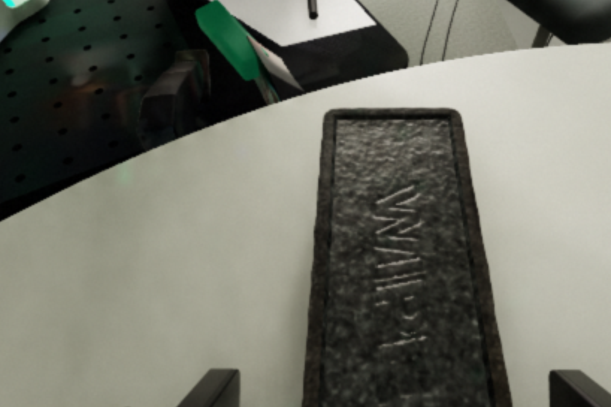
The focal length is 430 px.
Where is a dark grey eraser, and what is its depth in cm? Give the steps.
Position in the image: (398, 225)
Edges: (311, 276), (489, 276)
Span in pixels = 489 - 311 = 178 px
Real span: about 4.8 cm
Depth = focal length * real span / span in pixels = 430 * 4.8 / 178 = 11.6 cm
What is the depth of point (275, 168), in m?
0.177
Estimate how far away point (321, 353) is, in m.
0.105
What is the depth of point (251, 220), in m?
0.163
